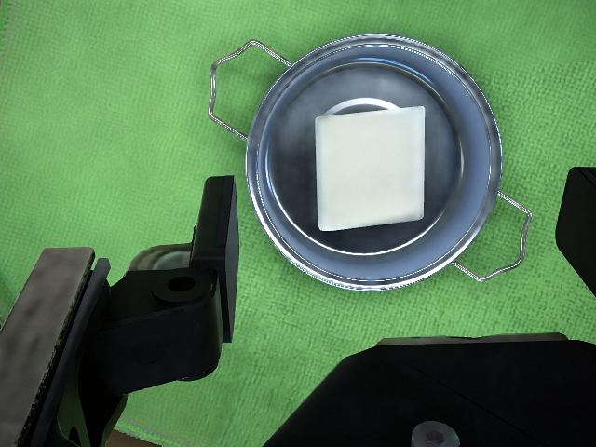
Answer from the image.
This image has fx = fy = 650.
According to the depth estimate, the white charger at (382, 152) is 25.7 centimetres from the camera.
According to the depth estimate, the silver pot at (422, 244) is 28.3 centimetres from the camera.
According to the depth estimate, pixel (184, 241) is 28.6 centimetres from the camera.
